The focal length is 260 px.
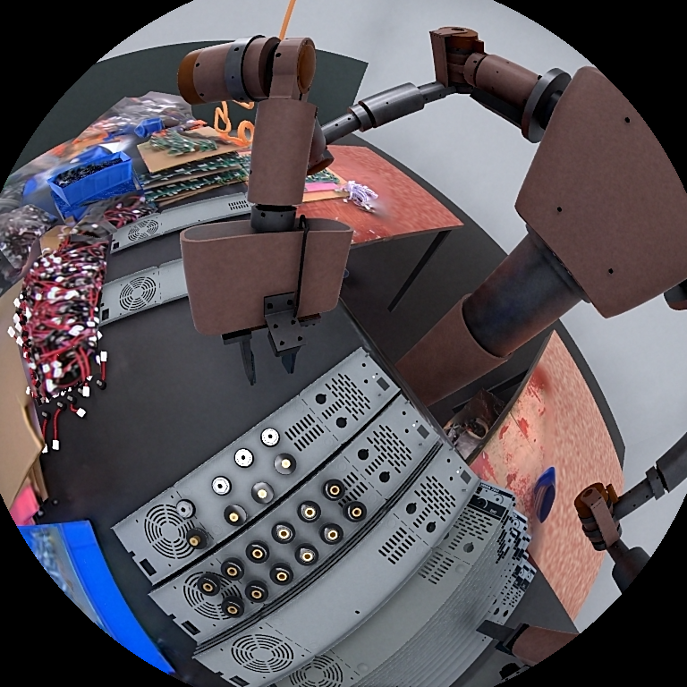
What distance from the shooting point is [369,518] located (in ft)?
1.018

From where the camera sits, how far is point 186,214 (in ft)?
1.723

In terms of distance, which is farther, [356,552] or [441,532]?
[441,532]

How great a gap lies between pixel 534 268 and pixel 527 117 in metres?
0.252

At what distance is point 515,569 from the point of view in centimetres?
30.1

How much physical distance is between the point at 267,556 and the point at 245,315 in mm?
289

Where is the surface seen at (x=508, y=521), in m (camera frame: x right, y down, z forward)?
(0.293, 0.316, 0.315)

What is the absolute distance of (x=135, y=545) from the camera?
0.202 metres

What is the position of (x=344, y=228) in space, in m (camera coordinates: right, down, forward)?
(0.001, -0.100, 0.210)

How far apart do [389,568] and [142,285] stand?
653mm

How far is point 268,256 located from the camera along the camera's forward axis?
179 millimetres

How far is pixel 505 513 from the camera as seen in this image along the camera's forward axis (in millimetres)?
317

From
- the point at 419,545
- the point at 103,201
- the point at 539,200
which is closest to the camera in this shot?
the point at 539,200

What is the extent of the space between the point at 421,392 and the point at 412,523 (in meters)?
0.402

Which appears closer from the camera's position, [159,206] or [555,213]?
[555,213]

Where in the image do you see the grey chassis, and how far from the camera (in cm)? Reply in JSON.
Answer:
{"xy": [199, 483], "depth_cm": 28.9}

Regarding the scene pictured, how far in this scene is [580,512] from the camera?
227 millimetres

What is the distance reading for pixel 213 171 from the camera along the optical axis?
592 millimetres
